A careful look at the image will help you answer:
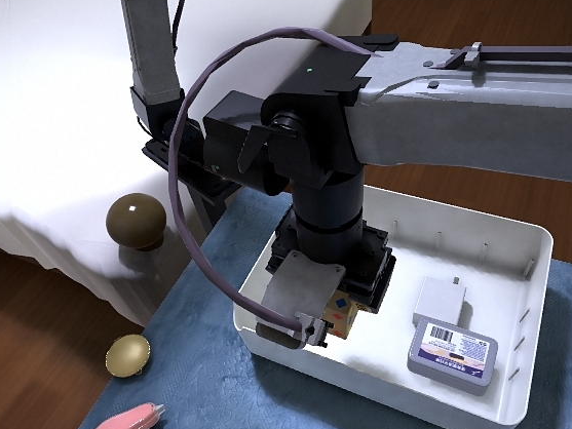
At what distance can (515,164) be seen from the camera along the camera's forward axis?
246 mm

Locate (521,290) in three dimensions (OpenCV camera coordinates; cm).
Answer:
(30.2, 9.8, 61.8)

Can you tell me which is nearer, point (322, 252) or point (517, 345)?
point (322, 252)

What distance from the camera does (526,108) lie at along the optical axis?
22.1 cm

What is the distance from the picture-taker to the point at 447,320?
0.575 meters

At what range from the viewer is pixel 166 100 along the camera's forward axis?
71.6 cm

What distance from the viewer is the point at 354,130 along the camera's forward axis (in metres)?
0.278

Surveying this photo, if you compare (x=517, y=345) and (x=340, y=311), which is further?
(x=517, y=345)

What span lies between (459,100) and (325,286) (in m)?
0.208

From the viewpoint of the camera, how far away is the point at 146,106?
0.706 meters

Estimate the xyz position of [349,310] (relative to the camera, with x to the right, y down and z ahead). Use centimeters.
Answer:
(6.2, 9.4, 47.4)

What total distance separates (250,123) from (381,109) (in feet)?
0.414

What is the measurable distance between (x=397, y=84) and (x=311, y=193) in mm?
116

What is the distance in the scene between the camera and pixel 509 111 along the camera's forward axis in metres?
0.227

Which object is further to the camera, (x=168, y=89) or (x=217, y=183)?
(x=217, y=183)

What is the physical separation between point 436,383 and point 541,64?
427mm

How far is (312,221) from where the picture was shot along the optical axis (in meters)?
0.375
